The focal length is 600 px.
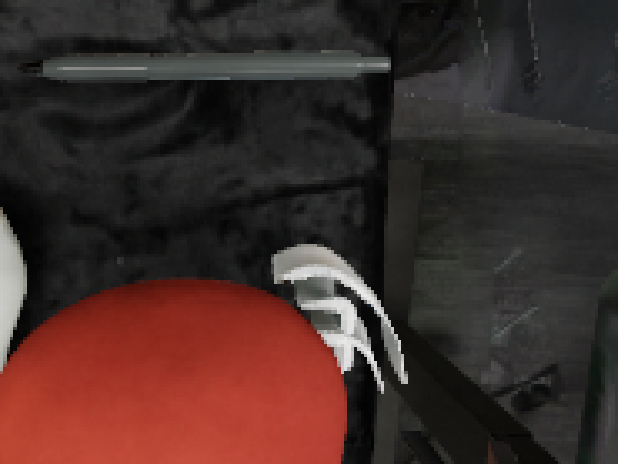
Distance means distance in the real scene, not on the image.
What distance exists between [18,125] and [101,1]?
0.059 meters

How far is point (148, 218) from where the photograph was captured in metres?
0.240

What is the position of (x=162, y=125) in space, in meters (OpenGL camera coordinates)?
(-0.062, 0.043, -0.234)

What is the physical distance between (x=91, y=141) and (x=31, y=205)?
0.036 meters

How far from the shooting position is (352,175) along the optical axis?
0.835ft

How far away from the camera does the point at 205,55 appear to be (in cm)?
22.5

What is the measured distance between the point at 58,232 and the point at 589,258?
1245 mm

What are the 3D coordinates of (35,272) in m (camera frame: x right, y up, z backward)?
(-0.115, -0.016, -0.233)

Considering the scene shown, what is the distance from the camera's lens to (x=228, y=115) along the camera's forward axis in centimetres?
23.8

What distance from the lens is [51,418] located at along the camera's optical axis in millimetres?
111

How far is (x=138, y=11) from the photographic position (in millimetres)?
225

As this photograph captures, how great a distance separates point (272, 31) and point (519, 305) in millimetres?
1160

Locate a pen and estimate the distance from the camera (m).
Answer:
[252,68], 0.227 m

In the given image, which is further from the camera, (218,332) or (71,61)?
(71,61)

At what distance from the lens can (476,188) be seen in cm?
123.7

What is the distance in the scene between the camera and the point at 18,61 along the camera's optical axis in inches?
8.56
